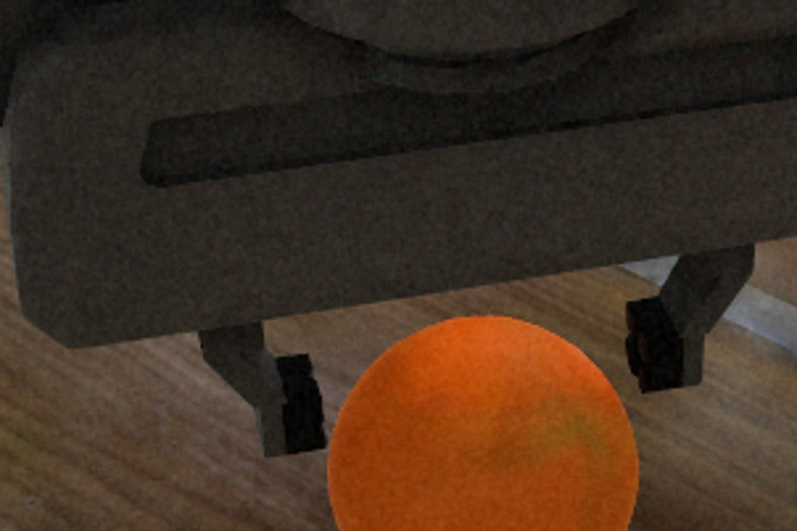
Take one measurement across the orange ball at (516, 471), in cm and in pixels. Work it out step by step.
Physical size ≈ 7.5 cm
Edge pixels: (327, 471), (637, 471)
Apparent size = 637 - 327 = 310 px
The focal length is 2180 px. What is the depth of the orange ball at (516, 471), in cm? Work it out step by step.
Distance = focal length × physical size / apparent size = 2180 × 7.5 / 310 = 52.7 cm
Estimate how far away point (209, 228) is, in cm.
45.3
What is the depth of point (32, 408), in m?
0.62
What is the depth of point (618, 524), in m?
0.53
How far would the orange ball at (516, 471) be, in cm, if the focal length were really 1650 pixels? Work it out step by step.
Distance = focal length × physical size / apparent size = 1650 × 7.5 / 310 = 39.9 cm
